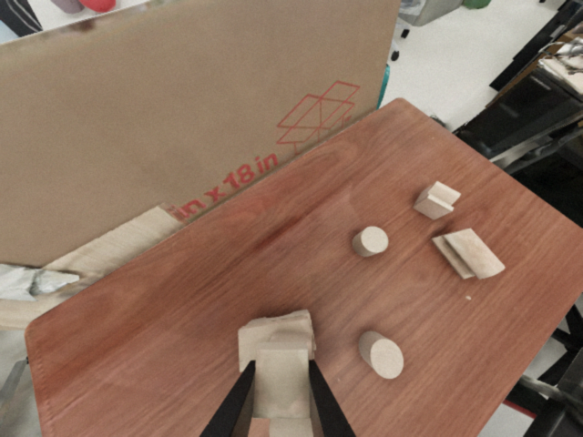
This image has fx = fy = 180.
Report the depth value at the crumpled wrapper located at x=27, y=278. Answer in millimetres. 180
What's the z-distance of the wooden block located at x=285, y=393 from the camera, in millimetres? 92
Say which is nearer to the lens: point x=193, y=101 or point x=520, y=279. point x=193, y=101
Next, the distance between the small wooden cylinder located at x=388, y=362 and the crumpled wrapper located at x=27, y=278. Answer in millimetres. 358
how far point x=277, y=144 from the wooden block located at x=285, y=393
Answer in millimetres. 255
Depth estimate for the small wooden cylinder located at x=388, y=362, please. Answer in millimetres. 152
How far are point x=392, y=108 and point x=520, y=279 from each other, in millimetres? 287
